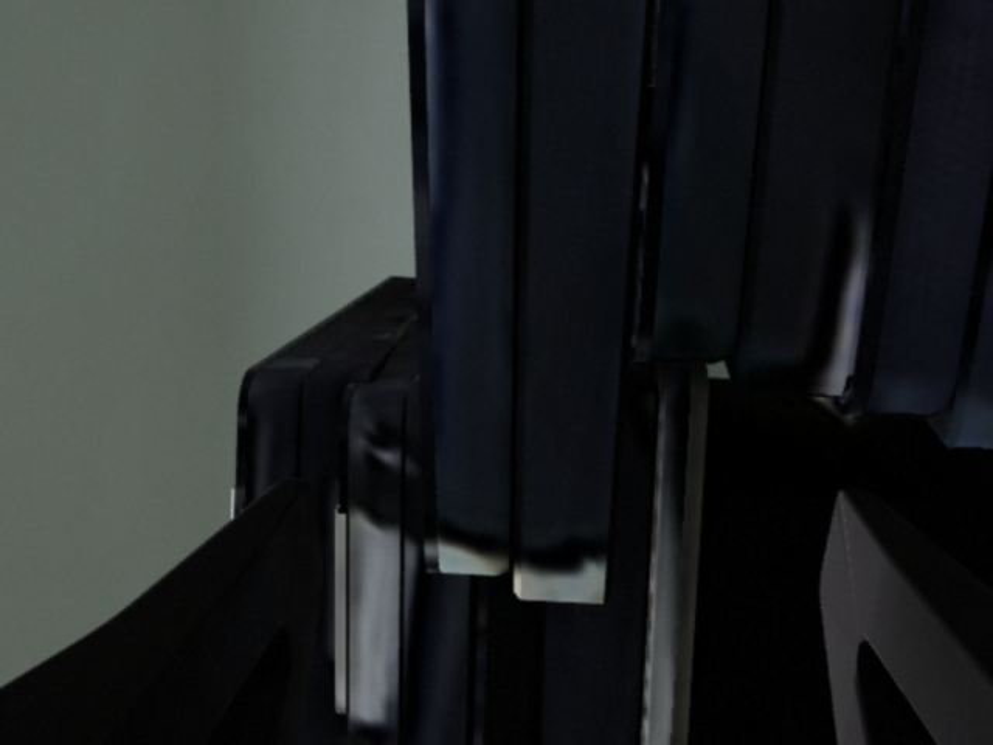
The surface at 775,334 is on the left or the right of the end effector? Tell me briefly.
Confirmed: right.
Fingertip proximity: the surface at 832,435 or the surface at 602,587? Tell me briefly.
The surface at 602,587 sits closer.
If the end effector travels 5cm straight along where it's pointed, does it stop short of the surface at 775,334? (Y/N)
N
